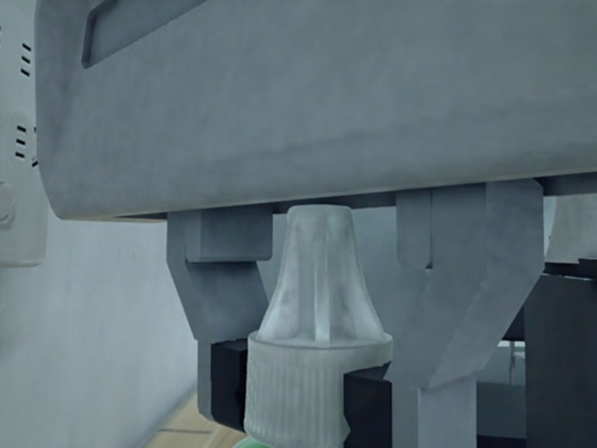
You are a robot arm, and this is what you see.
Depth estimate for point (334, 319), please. 3.7 inches
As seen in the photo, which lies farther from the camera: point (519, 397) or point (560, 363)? point (519, 397)
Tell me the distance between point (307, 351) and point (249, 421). 0.7 inches
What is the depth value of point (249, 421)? 3.6 inches
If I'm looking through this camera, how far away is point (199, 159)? 3.8 inches
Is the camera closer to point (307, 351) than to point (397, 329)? yes
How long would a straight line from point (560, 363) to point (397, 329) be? 21.7 inches
